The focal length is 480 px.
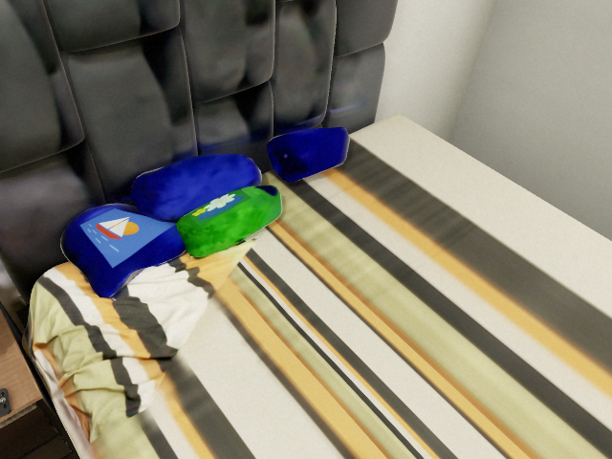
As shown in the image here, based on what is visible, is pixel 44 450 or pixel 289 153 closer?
pixel 44 450

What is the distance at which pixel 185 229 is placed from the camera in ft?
4.594

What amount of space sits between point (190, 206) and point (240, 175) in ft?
0.602

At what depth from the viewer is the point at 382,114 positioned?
7.531ft

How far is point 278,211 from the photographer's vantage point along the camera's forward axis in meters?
1.499

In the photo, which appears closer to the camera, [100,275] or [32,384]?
[32,384]

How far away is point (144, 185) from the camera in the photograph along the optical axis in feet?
4.668

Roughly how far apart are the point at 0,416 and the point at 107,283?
38.2cm

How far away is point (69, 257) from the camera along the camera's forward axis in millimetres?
1341

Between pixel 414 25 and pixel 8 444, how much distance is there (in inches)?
80.63

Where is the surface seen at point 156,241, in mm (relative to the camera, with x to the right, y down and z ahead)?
(-433, 35, 1376)

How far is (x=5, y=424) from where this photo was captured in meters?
1.133

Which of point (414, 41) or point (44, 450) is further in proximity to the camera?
point (414, 41)

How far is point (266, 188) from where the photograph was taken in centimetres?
151.4

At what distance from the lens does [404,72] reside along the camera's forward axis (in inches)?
86.81

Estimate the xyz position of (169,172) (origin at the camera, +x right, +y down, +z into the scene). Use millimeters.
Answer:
(-411, -171, 1432)

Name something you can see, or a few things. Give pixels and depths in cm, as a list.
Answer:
- green cushion [205, 228]: 141.0 cm
- blue square cushion [106, 229]: 135.7 cm
- dark blue pillow [331, 143]: 167.4 cm

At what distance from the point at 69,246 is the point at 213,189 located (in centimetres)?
43.8
